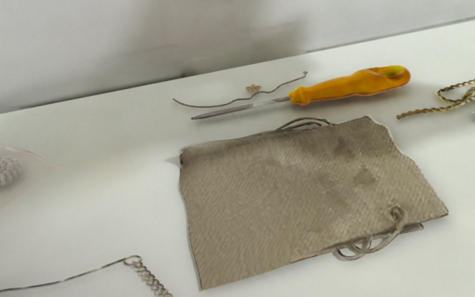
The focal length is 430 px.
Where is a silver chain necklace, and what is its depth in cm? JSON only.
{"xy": [145, 275], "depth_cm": 19.6}
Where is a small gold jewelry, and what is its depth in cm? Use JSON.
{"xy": [252, 88], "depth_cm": 33.2}
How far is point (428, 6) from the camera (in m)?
0.39
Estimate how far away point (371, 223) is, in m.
0.21
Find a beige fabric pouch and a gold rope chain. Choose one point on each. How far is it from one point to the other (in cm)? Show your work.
Beige fabric pouch: pixel (264, 206), depth ≈ 22.3 cm
Gold rope chain: pixel (402, 115), depth ≈ 28.2 cm
Gap in the image plane ≈ 10.8 cm
Depth gap = 28.2 - 22.3 = 5.9 cm
Straight-line distance = sqrt(gap in the image plane^2 + depth gap^2) = sqrt(10.8^2 + 5.9^2) = 12.3 cm
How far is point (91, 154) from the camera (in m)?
0.28
